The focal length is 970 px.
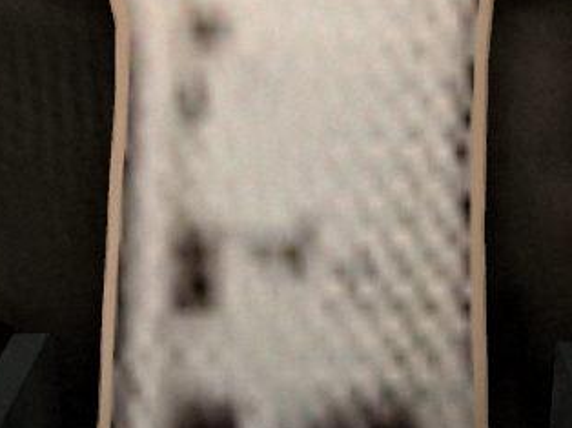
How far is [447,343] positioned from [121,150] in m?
0.029

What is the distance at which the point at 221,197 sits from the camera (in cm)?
7.3

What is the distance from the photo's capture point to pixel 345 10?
7.4 centimetres

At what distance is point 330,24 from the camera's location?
7.4 cm

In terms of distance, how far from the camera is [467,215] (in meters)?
0.073

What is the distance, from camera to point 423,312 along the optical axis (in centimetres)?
7.3

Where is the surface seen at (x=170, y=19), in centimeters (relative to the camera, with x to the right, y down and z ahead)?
(-0.9, -1.5, 7.4)

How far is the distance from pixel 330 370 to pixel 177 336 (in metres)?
0.012

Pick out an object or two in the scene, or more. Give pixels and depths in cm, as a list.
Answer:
- peeler [268, 285]: 7.4 cm

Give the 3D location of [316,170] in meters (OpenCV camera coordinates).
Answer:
(0.002, -0.003, 0.073)

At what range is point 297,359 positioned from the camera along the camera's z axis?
0.074 m

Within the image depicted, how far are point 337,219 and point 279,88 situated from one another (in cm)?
1.1

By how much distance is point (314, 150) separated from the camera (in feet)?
0.240

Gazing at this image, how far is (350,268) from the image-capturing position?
7.3 centimetres

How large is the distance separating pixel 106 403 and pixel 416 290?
0.025m
